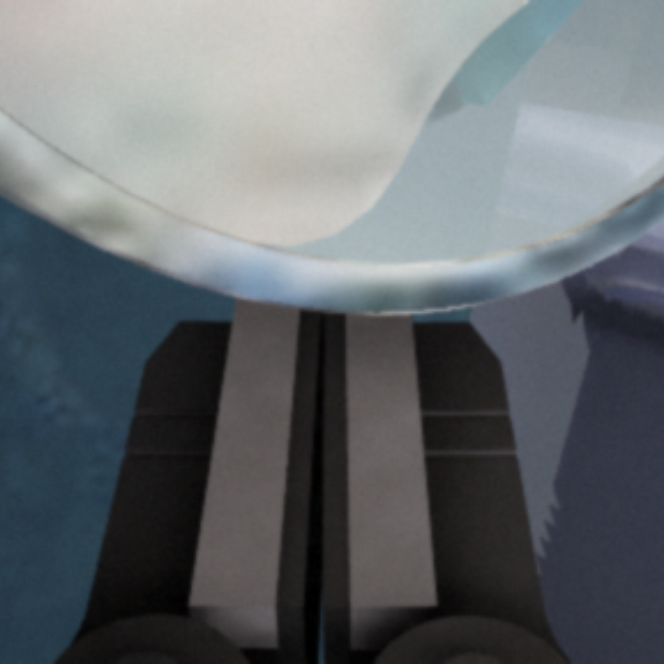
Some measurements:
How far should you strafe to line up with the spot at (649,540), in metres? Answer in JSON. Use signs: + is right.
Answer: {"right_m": 0.124}
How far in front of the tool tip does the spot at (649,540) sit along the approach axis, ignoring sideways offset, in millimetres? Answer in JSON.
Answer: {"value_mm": 239}
